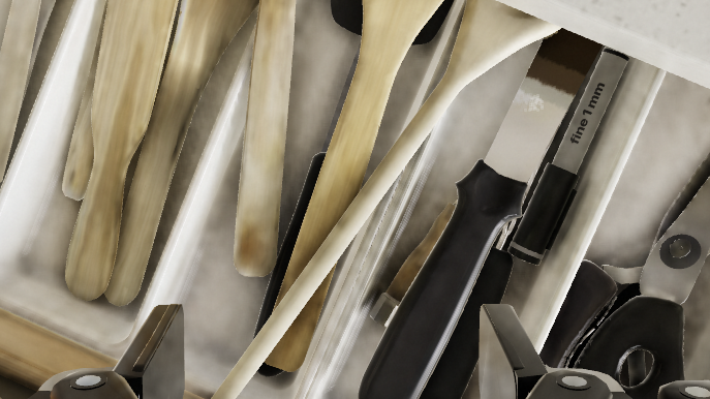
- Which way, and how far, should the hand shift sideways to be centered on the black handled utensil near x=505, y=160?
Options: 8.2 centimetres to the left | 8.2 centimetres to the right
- 8.2 centimetres to the right
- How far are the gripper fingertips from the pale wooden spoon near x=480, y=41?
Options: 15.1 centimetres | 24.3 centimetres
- 24.3 centimetres
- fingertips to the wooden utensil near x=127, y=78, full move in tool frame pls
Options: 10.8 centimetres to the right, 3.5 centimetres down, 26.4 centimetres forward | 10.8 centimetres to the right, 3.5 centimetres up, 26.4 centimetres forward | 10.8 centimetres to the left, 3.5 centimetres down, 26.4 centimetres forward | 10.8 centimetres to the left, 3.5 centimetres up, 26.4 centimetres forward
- 10.8 centimetres to the left, 3.5 centimetres up, 26.4 centimetres forward
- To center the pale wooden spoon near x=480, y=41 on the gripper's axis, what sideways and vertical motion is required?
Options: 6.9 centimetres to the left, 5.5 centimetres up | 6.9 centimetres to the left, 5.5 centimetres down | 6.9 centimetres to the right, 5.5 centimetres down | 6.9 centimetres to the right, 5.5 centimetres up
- 6.9 centimetres to the right, 5.5 centimetres up
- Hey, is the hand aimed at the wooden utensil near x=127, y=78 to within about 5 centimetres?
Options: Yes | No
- No
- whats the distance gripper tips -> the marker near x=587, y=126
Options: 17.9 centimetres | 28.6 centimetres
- 28.6 centimetres
